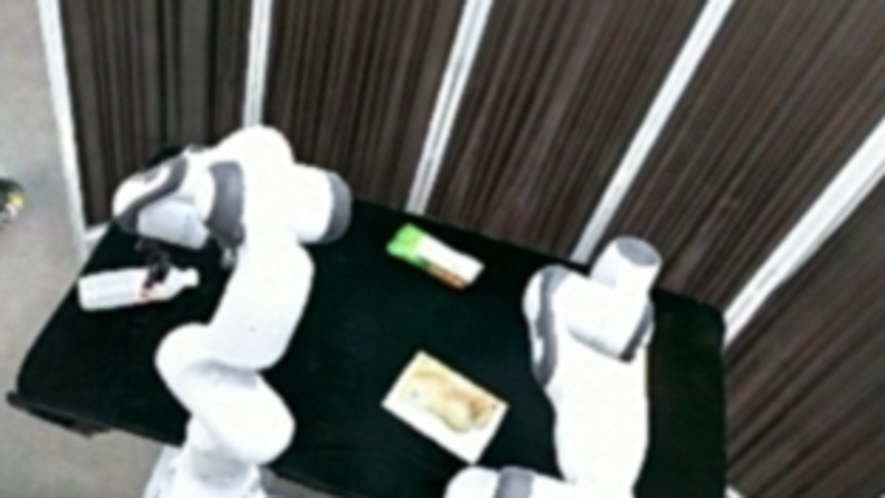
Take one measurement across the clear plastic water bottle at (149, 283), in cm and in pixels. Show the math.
Physical size ≈ 21.4 cm
Edge pixels: (79, 294), (189, 277)
Apparent size = √((189 − 79)² + (294 − 277)²) = 111 px
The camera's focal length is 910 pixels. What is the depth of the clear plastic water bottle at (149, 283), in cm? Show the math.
Depth = focal length × physical size / apparent size = 910 × 21.4 / 111 = 175.4 cm
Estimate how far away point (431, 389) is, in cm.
184.0
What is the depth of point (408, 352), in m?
1.92
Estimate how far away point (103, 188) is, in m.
2.53
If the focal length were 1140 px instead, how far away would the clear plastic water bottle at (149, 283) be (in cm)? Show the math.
Depth = focal length × physical size / apparent size = 1140 × 21.4 / 111 = 219.8 cm
